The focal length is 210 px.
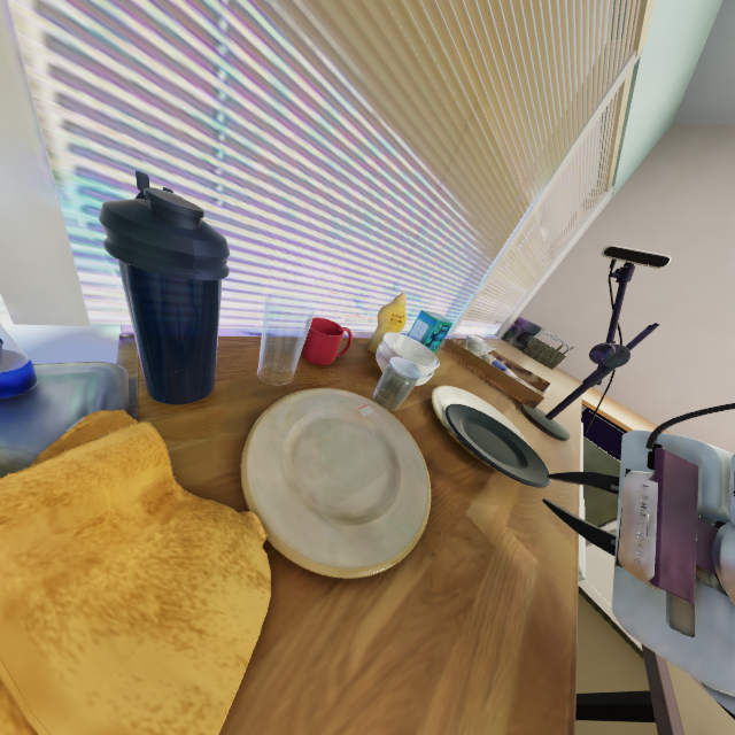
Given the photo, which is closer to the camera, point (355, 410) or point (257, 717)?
point (257, 717)

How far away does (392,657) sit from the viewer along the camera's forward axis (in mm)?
179

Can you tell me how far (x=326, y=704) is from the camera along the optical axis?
0.494ft

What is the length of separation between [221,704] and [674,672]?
2.606ft

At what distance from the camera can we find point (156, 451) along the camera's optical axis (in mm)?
180

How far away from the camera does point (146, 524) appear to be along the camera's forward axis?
0.156 m

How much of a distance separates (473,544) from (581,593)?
1984mm

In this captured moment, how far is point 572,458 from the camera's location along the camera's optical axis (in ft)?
1.931

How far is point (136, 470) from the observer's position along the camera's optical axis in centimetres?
16.4

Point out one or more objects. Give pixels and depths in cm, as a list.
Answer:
- tall clear glass [285, 334]: 32.1 cm
- dark shaker bottle [184, 309]: 21.6 cm
- dark plate [470, 419]: 51.5 cm
- red mug [323, 335]: 43.1 cm
- yellow bottle [388, 318]: 57.8 cm

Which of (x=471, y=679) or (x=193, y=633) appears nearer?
(x=193, y=633)

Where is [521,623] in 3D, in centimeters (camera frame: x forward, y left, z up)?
(23.5, -17.1, -28.2)

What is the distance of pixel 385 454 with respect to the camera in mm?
342

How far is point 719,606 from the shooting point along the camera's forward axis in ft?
0.550

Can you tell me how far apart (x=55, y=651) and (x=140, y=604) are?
3.1 cm

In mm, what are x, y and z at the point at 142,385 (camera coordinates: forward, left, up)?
(285, 301, -24)

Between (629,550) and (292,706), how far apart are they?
288mm

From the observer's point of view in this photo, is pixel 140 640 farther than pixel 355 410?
No
